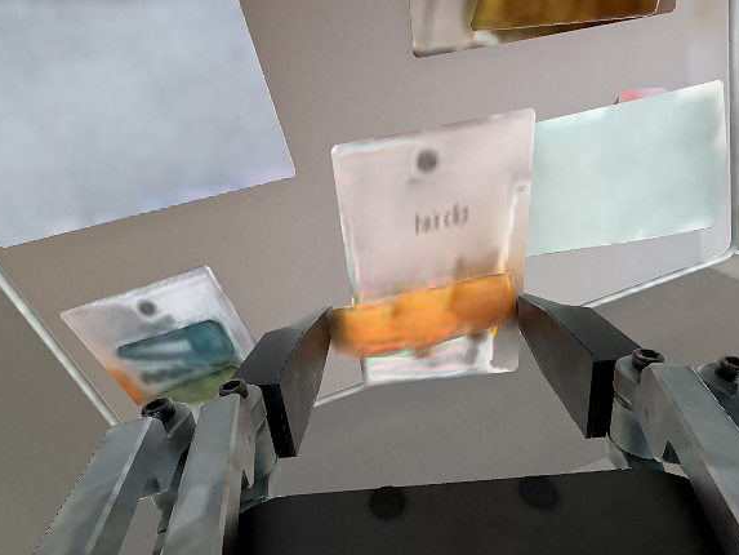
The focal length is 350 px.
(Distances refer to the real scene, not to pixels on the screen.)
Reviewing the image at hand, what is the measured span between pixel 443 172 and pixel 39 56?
0.129 metres

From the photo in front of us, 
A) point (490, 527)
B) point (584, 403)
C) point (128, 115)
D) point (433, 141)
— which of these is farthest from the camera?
point (128, 115)

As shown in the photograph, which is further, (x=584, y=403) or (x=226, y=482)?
(x=584, y=403)

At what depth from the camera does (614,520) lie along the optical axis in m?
0.039

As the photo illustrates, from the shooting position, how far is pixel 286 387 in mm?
83

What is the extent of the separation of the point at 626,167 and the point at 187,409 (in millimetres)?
172

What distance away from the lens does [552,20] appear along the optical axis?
11.9cm

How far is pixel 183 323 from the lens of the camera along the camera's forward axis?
0.154 metres

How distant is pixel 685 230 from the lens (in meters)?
0.145

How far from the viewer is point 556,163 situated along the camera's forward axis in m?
0.138

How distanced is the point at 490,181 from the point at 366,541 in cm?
9.6

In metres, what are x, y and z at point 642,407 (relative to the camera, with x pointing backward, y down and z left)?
(-0.057, 0.022, -0.047)

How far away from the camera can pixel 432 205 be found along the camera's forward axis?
110 millimetres

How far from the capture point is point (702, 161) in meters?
0.138

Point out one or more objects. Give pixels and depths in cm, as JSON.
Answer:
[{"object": "hair accessory packet", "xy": [672, 160], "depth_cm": 13.7}, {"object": "clip card", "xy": [417, 260], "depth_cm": 11.7}]

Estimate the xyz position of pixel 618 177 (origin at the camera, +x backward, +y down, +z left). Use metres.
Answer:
(-0.139, -0.042, -0.104)

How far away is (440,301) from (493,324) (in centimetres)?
2.2

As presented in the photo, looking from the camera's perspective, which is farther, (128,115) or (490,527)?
(128,115)
